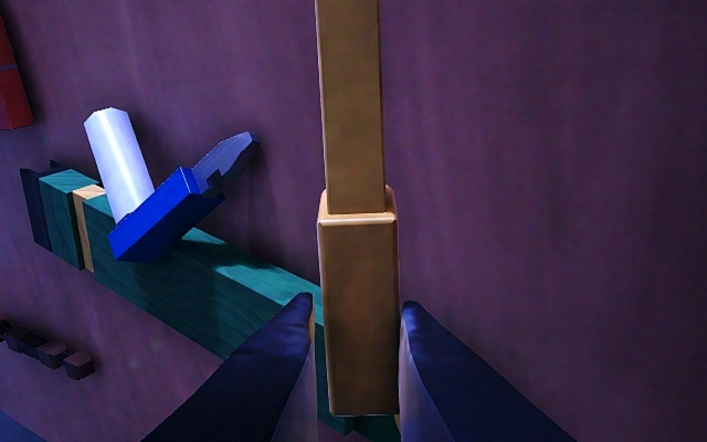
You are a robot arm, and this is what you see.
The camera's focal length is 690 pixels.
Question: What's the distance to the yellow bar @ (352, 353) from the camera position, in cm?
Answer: around 9.9 cm

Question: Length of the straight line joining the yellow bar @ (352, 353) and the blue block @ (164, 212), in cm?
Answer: around 8.7 cm

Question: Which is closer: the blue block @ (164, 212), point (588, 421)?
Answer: point (588, 421)

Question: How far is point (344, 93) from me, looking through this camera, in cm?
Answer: around 8.8 cm

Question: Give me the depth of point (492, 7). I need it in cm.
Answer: around 11.5 cm

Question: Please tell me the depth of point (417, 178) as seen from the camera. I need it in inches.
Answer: around 5.4 in

